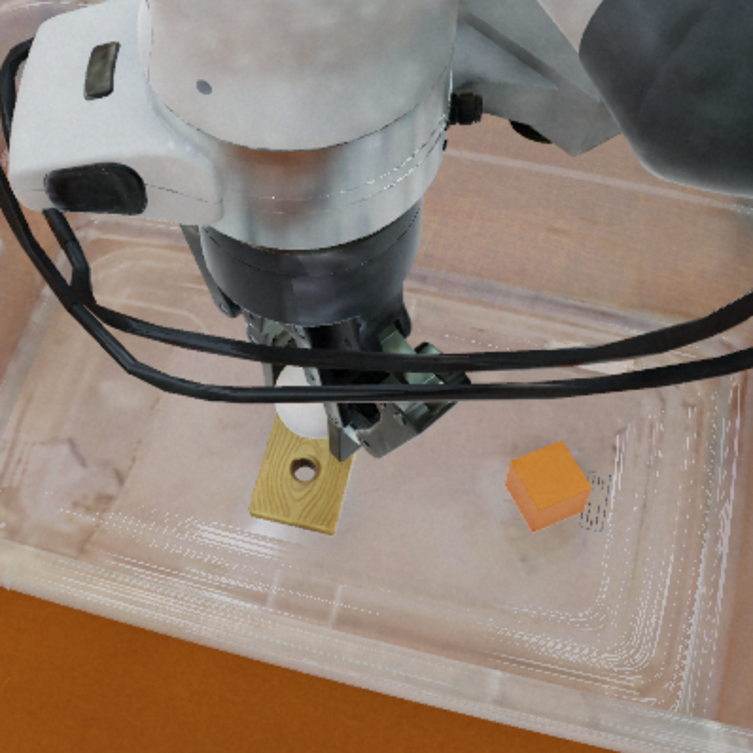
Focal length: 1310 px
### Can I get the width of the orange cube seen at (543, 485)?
3.3 centimeters

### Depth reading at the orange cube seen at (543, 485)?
55.3 centimeters

